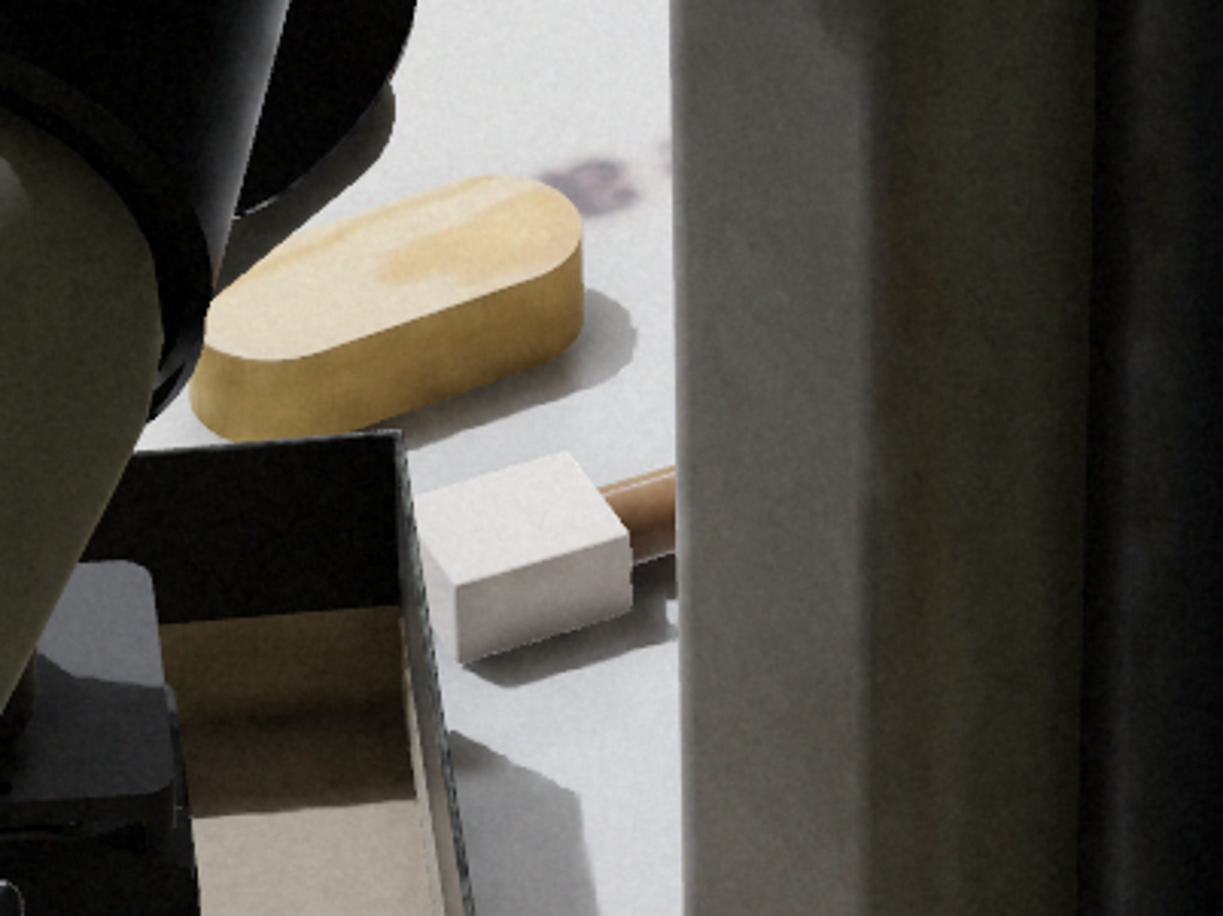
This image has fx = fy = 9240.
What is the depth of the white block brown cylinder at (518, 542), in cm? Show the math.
True span ≈ 3.6 cm
Endpoints: (497, 471), (547, 638)
Span in the image = √((547 - 497)² + (638 - 471)²) = 174 px
Distance from the camera = focal length × true span / span in the image = 9240 × 3.6 / 174 = 191.2 cm
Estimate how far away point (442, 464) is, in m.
1.87
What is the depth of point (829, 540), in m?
1.33
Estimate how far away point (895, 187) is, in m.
1.27
